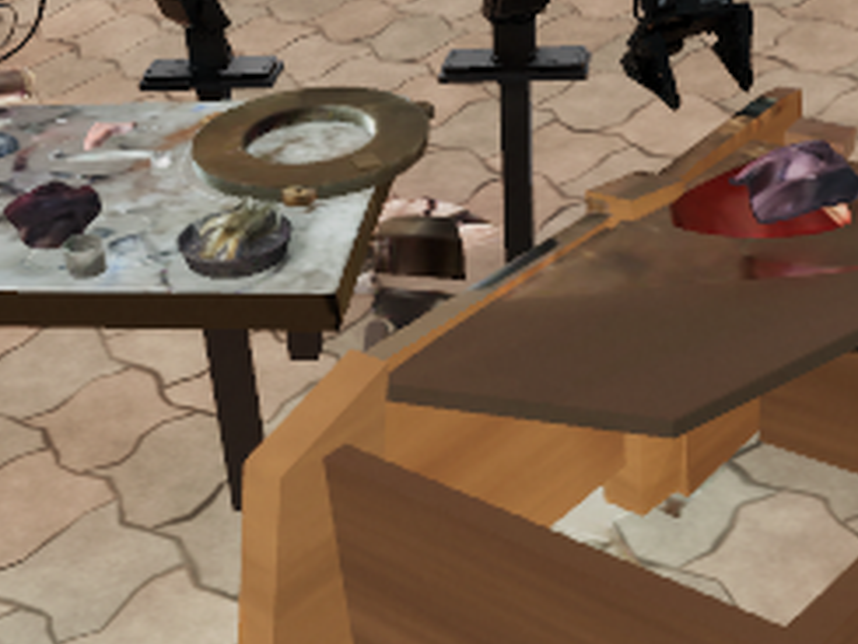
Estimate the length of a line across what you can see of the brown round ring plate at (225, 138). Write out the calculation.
Actual span ~ 32.3 cm
Edges: (189, 147), (426, 147)
Span in the image = 426 - 189 = 237 px
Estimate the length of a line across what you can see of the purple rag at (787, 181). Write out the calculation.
Actual span ~ 11.3 cm
Edges: (749, 192), (850, 165)
Span in the image = sqrt((850 - 749)**2 + (192 - 165)**2) = 105 px
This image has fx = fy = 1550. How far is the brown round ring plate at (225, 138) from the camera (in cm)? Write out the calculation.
Depth = focal length * actual span / span in the image = 1550 * 32.3 / 237 = 211.2 cm
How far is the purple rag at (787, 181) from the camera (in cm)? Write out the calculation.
Depth = focal length * actual span / span in the image = 1550 * 11.3 / 105 = 166.8 cm
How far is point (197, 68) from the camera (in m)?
2.34
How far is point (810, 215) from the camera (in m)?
1.59
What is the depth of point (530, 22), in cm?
218.8
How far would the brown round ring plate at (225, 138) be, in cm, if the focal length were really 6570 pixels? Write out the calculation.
Depth = focal length * actual span / span in the image = 6570 * 32.3 / 237 = 895.4 cm
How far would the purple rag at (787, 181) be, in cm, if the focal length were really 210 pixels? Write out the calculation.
Depth = focal length * actual span / span in the image = 210 * 11.3 / 105 = 22.6 cm
